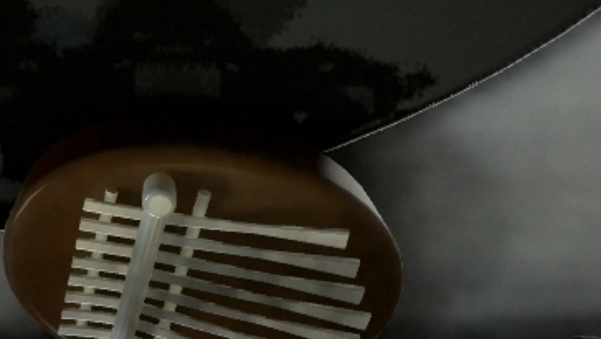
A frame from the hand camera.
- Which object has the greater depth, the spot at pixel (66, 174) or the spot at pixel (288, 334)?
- Measured from the camera, the farther of the spot at pixel (66, 174) and the spot at pixel (288, 334) is the spot at pixel (288, 334).
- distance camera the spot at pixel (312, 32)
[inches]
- The spot at pixel (312, 32) lies at roughly 4.0 inches from the camera.
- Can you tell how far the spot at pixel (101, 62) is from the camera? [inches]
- Relative to the camera, the spot at pixel (101, 62) sits at a depth of 3.8 inches.
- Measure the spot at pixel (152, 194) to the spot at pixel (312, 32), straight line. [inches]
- Straight-line distance, the spot at pixel (152, 194) to the spot at pixel (312, 32): 1.6 inches.
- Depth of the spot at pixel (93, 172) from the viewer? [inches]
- The camera sees the spot at pixel (93, 172) at a depth of 3.4 inches.
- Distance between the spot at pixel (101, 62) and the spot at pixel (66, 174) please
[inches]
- A straight line from the spot at pixel (101, 62) to the spot at pixel (66, 174) would be 0.9 inches long.
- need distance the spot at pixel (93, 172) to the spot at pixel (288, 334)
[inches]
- The estimated distance from the spot at pixel (288, 334) to the spot at pixel (93, 172) is 1.8 inches.
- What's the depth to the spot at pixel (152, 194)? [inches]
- From the look of it, the spot at pixel (152, 194) is 3.3 inches from the camera.
